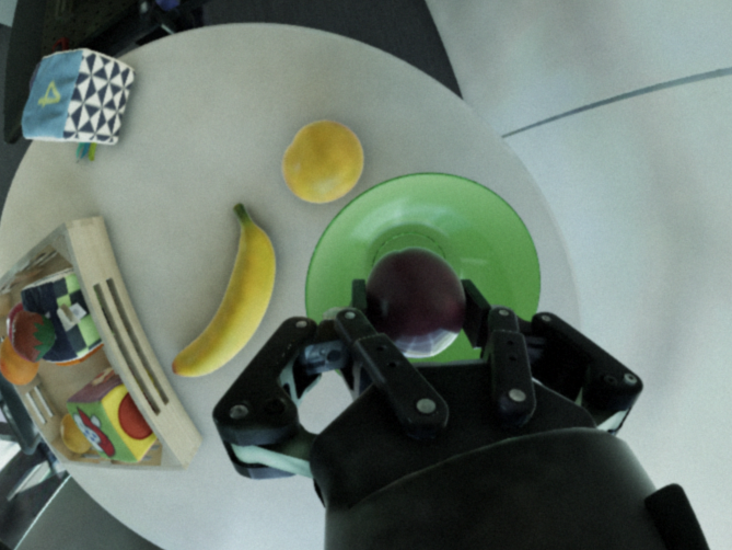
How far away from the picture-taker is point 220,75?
22.7 cm

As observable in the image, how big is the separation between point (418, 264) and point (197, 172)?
8.68 inches

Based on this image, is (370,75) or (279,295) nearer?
(370,75)

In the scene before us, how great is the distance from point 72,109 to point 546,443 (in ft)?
1.074

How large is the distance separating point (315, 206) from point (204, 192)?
103mm

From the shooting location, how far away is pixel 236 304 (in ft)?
0.765

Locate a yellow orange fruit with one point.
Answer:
(334,147)

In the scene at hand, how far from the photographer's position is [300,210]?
26.0 cm

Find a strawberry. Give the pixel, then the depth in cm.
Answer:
(27,339), 15.7 cm

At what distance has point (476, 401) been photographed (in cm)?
8.3

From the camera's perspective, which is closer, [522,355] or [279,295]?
[522,355]

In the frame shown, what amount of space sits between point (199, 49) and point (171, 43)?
0.127 feet

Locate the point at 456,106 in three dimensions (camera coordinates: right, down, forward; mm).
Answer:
(77, -144, 241)

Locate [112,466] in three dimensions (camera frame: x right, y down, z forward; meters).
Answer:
(-0.330, 0.244, 0.268)

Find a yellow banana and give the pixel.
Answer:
(254, 277)

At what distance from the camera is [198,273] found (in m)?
0.270

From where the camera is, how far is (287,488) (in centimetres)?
33.8

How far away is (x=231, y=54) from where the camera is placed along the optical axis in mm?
222

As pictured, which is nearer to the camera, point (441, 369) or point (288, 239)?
point (441, 369)

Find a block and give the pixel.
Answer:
(68, 94)

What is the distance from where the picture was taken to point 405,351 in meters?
0.144
